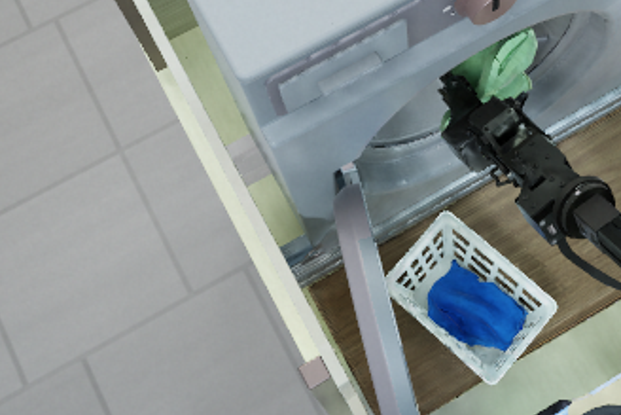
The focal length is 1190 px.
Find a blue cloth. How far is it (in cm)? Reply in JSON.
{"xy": [496, 326], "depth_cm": 116.7}
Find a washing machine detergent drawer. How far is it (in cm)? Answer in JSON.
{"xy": [366, 59], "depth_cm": 85.2}
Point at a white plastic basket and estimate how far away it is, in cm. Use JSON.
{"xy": [402, 266], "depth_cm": 116.9}
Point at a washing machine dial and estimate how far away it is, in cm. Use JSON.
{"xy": [489, 2], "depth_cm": 85.5}
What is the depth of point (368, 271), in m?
0.883
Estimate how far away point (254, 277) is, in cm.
208.6
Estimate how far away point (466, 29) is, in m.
0.913
